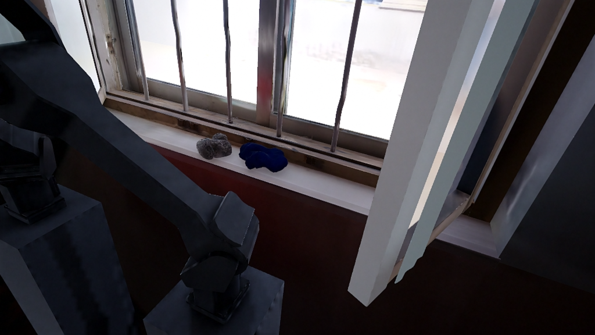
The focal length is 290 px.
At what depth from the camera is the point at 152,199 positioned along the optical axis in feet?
1.022

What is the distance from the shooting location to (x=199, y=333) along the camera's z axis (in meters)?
0.373

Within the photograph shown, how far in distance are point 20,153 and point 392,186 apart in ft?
1.848

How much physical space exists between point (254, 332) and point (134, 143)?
277 millimetres

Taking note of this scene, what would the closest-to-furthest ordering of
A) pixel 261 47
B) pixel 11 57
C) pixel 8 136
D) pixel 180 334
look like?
pixel 11 57
pixel 180 334
pixel 8 136
pixel 261 47

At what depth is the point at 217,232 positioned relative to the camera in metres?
0.309

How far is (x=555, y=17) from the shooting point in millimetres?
410

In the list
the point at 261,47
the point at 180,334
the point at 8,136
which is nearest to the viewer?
the point at 180,334

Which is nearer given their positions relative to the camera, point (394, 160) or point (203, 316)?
point (394, 160)

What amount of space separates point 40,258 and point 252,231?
1.361ft

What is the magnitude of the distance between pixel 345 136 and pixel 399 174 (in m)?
0.526

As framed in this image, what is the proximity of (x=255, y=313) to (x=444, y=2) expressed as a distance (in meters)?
0.411

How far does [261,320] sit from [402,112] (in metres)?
0.324

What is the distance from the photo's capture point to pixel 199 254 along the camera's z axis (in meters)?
0.325

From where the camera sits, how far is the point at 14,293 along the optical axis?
591 millimetres

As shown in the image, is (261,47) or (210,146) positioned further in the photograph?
(261,47)

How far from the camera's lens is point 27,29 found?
0.951 feet

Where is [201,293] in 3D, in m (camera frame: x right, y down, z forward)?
(-0.121, 0.160, 0.367)

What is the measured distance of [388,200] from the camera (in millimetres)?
304

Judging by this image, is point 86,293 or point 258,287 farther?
point 86,293

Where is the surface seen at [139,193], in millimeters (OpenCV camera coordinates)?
(-168, 27, 309)

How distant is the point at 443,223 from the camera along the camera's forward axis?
1.614 feet

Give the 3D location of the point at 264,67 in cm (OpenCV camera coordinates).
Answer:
(-9.2, -28.1, 81.3)
